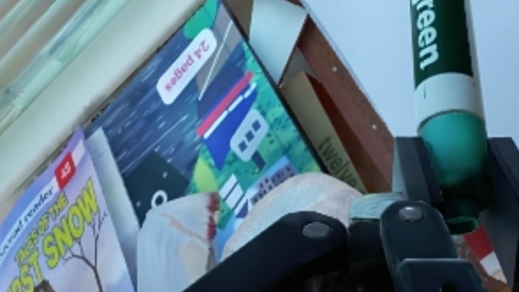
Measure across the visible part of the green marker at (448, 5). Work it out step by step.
Actual size ≈ 1.7 cm
Opposite edges: (409, 11), (471, 3)
Size in pixels = √((471 - 409)² + (11 - 3)²) = 63 px
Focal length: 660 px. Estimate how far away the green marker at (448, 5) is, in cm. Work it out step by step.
Distance = focal length · actual size / size in pixels = 660 · 1.7 / 63 = 17.8 cm
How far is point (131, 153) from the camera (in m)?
0.45
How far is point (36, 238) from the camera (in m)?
0.47
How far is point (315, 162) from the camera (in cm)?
36.5
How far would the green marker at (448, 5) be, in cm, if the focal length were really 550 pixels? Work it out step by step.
Distance = focal length · actual size / size in pixels = 550 · 1.7 / 63 = 14.8 cm
